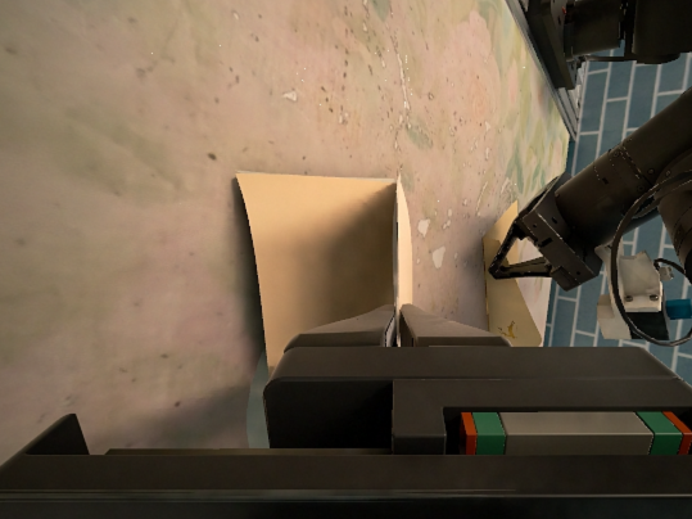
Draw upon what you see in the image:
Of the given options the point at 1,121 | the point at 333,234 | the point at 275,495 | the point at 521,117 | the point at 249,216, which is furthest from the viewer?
the point at 521,117

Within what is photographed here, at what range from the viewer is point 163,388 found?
128mm

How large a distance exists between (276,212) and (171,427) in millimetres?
84

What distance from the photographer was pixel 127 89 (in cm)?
11.0

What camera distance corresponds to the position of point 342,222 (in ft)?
0.534

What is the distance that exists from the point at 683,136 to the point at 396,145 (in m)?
0.166

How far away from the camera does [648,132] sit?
0.183 metres

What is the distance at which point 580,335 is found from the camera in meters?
0.623

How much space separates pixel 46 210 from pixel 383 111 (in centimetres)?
15.1

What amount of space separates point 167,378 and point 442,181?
207mm

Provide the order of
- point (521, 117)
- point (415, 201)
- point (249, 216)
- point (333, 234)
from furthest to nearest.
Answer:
point (521, 117) → point (415, 201) → point (333, 234) → point (249, 216)

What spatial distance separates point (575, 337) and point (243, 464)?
769 millimetres

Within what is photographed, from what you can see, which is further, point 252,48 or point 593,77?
point 593,77

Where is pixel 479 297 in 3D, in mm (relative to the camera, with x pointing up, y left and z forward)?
(-38, -140, 336)

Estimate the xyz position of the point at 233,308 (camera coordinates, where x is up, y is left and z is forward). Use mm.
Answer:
(-19, 42, 142)

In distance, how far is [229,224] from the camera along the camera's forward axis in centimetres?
13.7

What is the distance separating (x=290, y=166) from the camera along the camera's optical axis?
0.153 metres

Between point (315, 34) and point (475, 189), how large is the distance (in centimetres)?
20.0

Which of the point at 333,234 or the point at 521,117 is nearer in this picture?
the point at 333,234

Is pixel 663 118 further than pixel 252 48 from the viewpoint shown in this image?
Yes

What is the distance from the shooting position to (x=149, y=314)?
0.122m

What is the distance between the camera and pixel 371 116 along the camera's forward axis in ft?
0.608

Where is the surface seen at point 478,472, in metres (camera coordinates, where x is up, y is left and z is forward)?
(-0.025, -0.016, 0.038)
